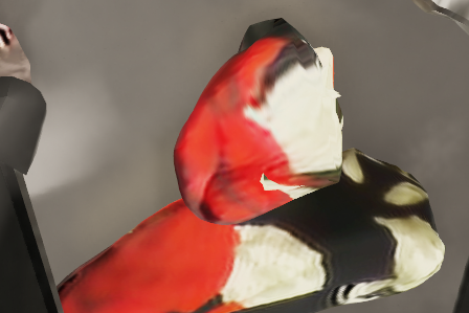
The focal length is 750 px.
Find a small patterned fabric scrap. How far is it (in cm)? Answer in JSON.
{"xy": [273, 127], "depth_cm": 15.2}
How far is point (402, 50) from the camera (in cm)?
17.8
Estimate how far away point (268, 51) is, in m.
0.153
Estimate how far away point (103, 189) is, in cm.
19.9
